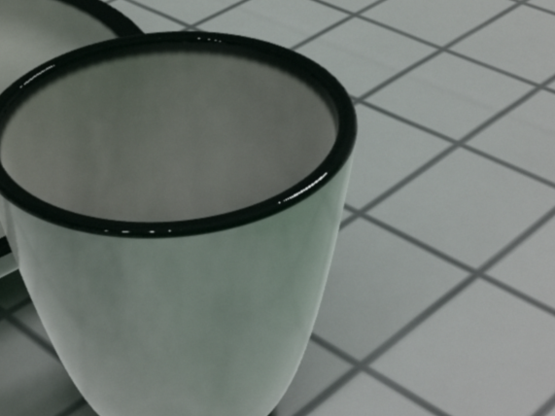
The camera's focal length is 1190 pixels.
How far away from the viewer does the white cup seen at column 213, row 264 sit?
approximately 211 mm
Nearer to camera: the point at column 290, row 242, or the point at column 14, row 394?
the point at column 290, row 242
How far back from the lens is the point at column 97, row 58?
approximately 258 mm
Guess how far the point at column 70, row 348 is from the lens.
approximately 237 mm
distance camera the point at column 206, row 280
approximately 213 mm
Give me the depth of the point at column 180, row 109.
approximately 269 mm
